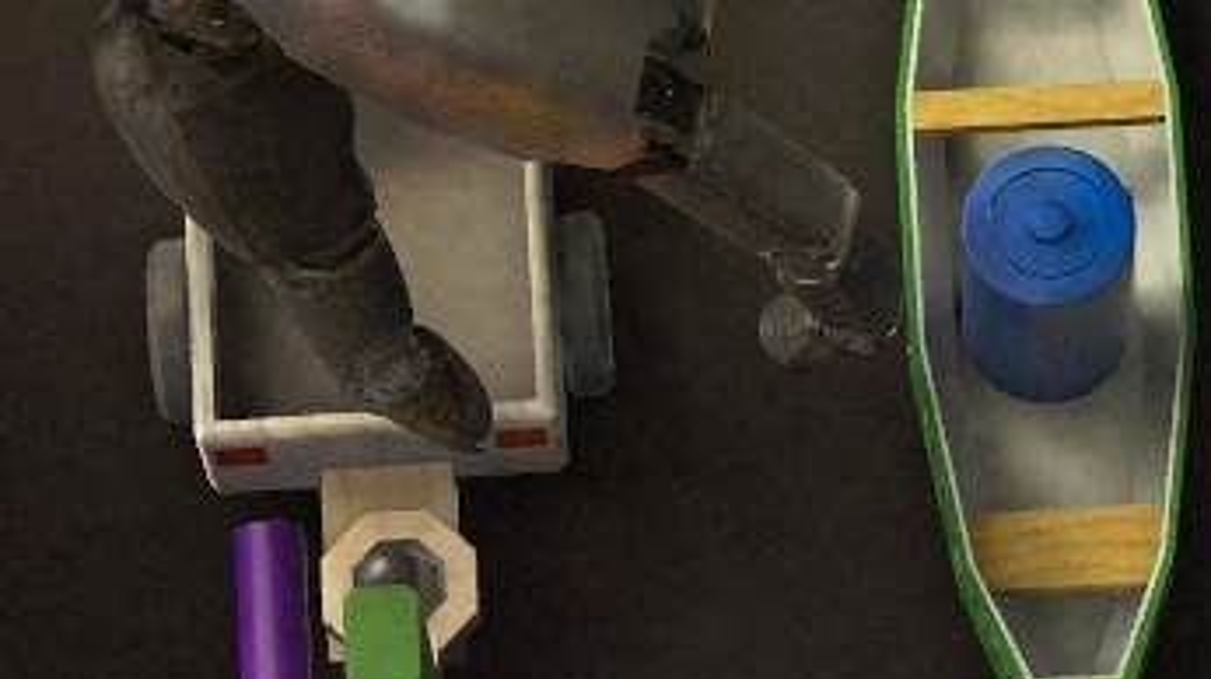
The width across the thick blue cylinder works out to 0.03 m.
